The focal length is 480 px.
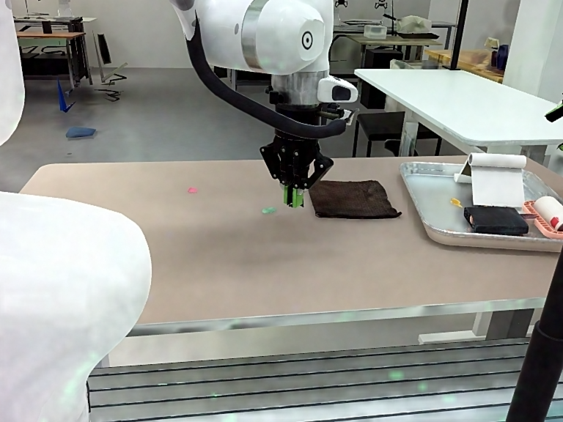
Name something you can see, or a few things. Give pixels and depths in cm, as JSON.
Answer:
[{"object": "dark brown folded cloth", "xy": [345, 201], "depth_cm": 93.9}, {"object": "white stand", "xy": [498, 182], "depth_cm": 97.1}]

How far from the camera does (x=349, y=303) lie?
0.660 metres

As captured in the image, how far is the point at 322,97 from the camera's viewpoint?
71.6cm

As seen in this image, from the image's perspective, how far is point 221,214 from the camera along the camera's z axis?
89.4 cm

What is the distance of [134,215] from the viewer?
88.0cm

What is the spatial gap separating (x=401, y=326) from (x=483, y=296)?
137.9 centimetres

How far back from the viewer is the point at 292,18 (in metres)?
0.589

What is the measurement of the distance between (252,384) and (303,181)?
1.069 ft

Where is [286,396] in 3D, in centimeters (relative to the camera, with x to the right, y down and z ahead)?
(0.8, 26.9, 69.6)

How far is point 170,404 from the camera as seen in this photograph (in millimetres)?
675

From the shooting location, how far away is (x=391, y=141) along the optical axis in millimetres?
2664

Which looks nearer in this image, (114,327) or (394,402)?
(114,327)

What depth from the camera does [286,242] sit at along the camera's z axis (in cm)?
80.8

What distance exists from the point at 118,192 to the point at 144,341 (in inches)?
42.25

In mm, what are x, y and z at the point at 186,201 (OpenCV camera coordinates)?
(-185, -18, 938)

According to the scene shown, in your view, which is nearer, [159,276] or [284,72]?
[284,72]

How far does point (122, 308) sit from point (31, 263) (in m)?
0.063
